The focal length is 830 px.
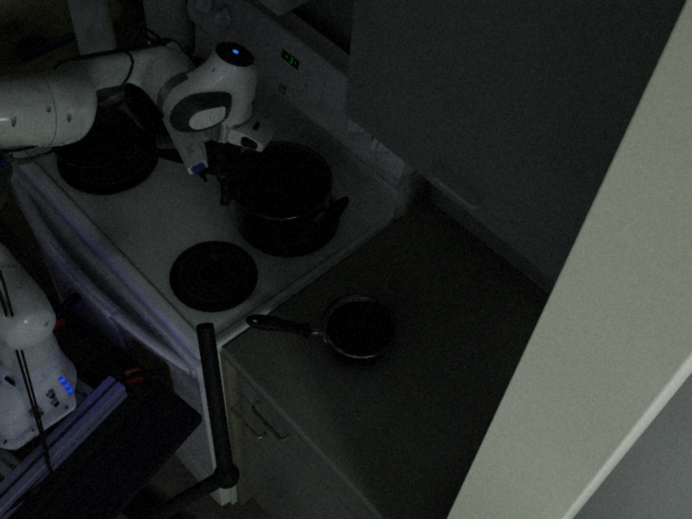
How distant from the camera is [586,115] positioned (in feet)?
3.464

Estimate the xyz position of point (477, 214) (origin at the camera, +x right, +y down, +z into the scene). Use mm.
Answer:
(212, -72, 1340)

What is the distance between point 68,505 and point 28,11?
1.639 metres

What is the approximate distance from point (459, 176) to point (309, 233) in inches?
23.23

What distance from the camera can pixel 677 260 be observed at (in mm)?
584

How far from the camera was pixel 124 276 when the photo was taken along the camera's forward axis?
5.880ft

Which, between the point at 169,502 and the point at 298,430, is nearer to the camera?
the point at 169,502

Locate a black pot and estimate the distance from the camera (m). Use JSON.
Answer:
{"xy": [302, 231], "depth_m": 1.817}

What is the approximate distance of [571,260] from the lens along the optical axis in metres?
0.668

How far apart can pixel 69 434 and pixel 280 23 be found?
3.300 feet

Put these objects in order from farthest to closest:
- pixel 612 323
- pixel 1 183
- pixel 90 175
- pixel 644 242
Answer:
1. pixel 90 175
2. pixel 1 183
3. pixel 612 323
4. pixel 644 242

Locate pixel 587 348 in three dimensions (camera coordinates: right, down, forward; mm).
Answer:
(208, 76, 713)

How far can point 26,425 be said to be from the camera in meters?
1.654

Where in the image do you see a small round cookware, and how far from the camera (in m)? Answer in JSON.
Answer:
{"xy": [356, 314], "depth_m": 1.632}

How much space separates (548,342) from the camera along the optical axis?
0.752m

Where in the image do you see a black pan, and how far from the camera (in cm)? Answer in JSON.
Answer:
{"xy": [286, 324], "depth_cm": 164.3}

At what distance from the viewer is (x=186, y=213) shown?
1911 millimetres

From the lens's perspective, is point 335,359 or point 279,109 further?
point 279,109

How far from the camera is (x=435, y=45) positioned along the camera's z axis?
3.930 ft

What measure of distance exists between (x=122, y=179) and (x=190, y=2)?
498 mm
